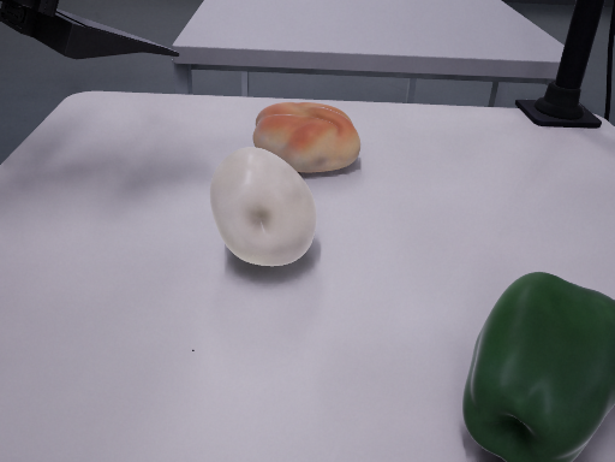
### Which lies at the greater depth: the white pear at pixel (249, 194) or the spot at (293, 116)? Tell me briefly.
It would be the spot at (293, 116).

### What's the straight distance from the spot at (293, 116) over to the white pear at pixel (249, 194)? Tell me briefly.
approx 190 millimetres

### Find the depth of the orange bread roll at pixel (326, 142). Tell me briefly.
Maybe 503 millimetres.

### From the camera, how far is the spot at (452, 284)? Tell me briefly.
About 393 millimetres from the camera.

### Depth reading at the spot at (100, 427)? Tell me briefly.
Its depth is about 283 millimetres.

### the spot at (412, 278) or the spot at (334, 11) nearer to camera
Tell me briefly.
Should be the spot at (412, 278).

### how much further back is the spot at (411, 15) compared to the spot at (107, 267)
Tell me briefly.
Estimated 698 millimetres.

### how far apart the spot at (411, 15) and the orange bread roll at pixel (326, 142)
Tell me briefly.
They're about 689 millimetres apart.

